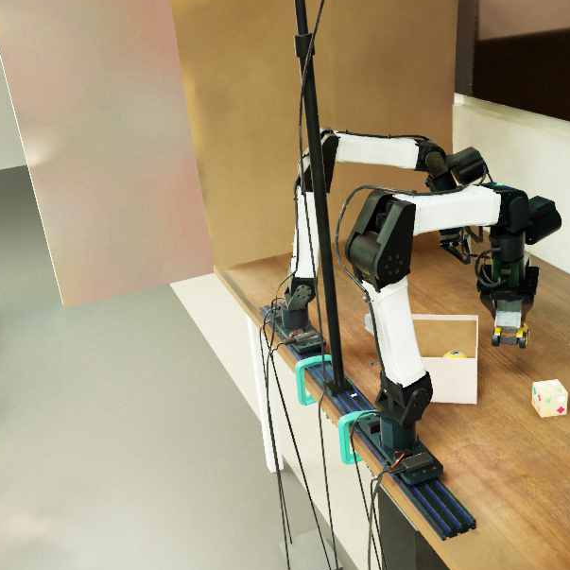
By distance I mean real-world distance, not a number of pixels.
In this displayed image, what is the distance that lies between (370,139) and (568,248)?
70.9cm

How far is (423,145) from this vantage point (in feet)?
5.178

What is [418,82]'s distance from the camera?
2249 mm

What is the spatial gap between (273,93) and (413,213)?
43.88 inches

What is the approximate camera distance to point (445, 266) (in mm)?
2092

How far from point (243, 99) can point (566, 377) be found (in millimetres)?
1135

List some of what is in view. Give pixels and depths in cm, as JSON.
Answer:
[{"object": "puzzle cube", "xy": [546, 402], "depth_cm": 139.7}]

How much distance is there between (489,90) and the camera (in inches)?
86.06

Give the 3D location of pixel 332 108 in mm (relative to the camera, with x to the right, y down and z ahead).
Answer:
(138, -514, 2187)

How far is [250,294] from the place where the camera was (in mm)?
2051

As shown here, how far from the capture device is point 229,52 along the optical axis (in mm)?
2016

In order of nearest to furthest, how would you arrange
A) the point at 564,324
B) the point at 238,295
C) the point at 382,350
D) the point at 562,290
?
the point at 382,350 < the point at 564,324 < the point at 562,290 < the point at 238,295

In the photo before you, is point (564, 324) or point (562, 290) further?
point (562, 290)

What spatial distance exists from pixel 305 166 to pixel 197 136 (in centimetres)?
61.1

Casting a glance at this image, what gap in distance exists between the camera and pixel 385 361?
4.079 feet

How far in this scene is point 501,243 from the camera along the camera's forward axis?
1.252 m

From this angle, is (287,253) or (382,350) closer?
(382,350)

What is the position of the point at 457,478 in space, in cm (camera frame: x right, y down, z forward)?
(29.8, 33.4, 128.0)
